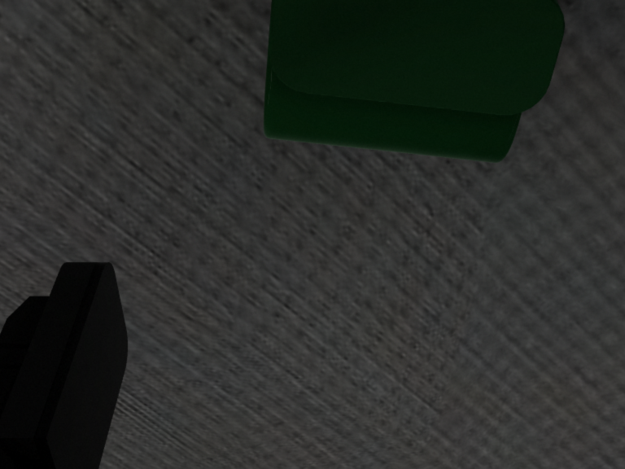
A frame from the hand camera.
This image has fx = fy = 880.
Say the depth of the point at (380, 267).
A. 9.5in
B. 13.5in
-> B
Estimate how far from the lens the point at (76, 209) is.
A. 50.7in
B. 99.9in
C. 25.8in
D. 13.1in
-> D
Which is closer to where the photo was taken from, the point at (308, 330) or the point at (185, 151)?
A. the point at (185, 151)
B. the point at (308, 330)
-> A
Report the depth value at the point at (544, 171).
A. 12.3in
B. 19.2in
-> A
How far from the point at (185, 151) is the point at (380, 267)?
A. 3.4in
B. 2.3in
-> A
How far off is the point at (218, 427) from whoever took this picture?
A. 7.2in
B. 15.8in
-> B
